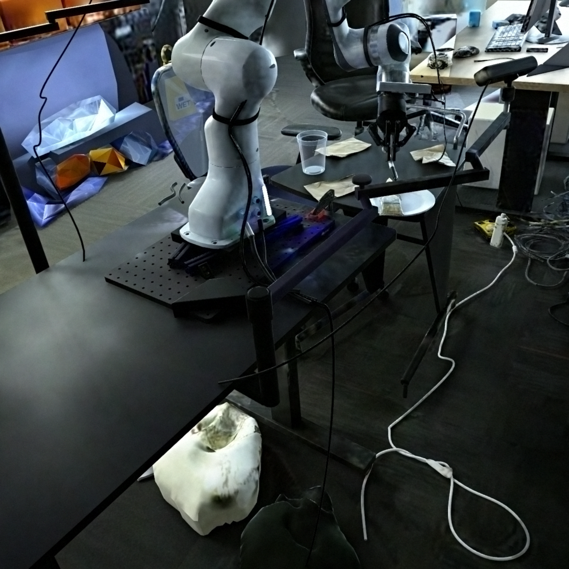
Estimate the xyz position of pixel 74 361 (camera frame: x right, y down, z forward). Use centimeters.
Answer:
(-37.6, 13.7, 107.8)

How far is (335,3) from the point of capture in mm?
1415

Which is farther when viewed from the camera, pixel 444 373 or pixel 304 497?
pixel 444 373

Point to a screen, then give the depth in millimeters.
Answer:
(540, 38), 2813 millimeters

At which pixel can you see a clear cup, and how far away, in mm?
(316,159), 1806 mm

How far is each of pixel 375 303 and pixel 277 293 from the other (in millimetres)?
1593

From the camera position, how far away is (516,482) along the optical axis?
1726mm

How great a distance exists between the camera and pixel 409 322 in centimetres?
235.1

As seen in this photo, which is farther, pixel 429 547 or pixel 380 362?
pixel 380 362

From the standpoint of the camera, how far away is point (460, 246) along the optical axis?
109.41 inches

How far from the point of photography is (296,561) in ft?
4.850

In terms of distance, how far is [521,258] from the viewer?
8.731 ft

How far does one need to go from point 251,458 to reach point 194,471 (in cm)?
16.4

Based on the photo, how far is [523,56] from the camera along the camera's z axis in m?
2.641

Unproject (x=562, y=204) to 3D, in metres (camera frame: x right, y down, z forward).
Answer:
(1.371, -0.396, 2.982)

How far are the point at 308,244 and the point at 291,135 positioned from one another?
1201mm

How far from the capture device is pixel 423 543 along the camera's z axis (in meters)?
1.594

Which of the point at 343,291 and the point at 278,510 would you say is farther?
the point at 343,291

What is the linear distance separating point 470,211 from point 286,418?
5.528 feet
